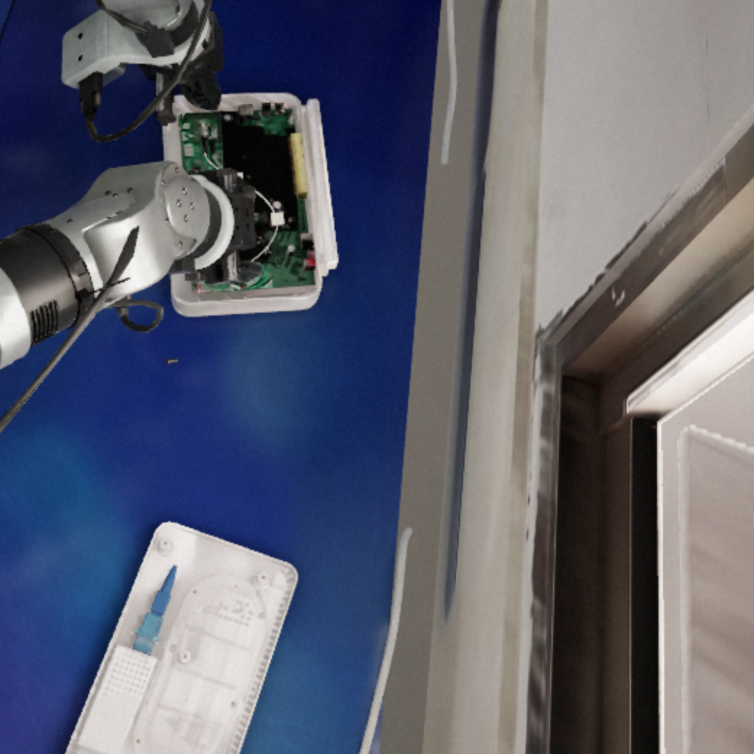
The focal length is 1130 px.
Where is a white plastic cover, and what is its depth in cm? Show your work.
Position in the image: (170, 714)
Endpoints: (110, 643), (258, 695)
Span in the image = sqrt((258 - 110)**2 + (695 - 643)**2) = 157 px
Actual span ~ 10.6 cm
Distance = focal length * actual span / span in the image = 1130 * 10.6 / 157 = 76.3 cm
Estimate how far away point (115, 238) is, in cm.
63.0
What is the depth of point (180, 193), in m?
0.694
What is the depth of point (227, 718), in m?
0.747
